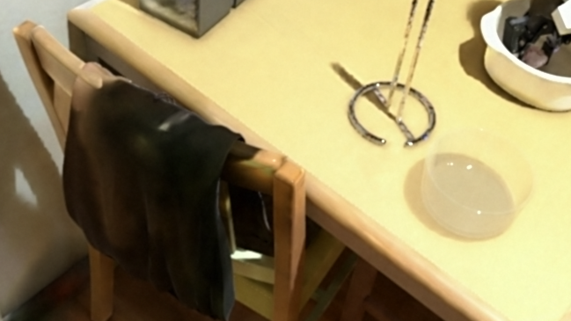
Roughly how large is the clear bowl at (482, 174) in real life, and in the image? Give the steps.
Actual size: about 14.6 cm
Edges: (425, 157), (525, 207)
Size in pixels = sqrt((525 - 425)^2 + (207 - 157)^2) = 112 px
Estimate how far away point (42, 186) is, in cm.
145.2
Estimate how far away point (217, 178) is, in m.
0.96
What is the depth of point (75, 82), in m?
1.00
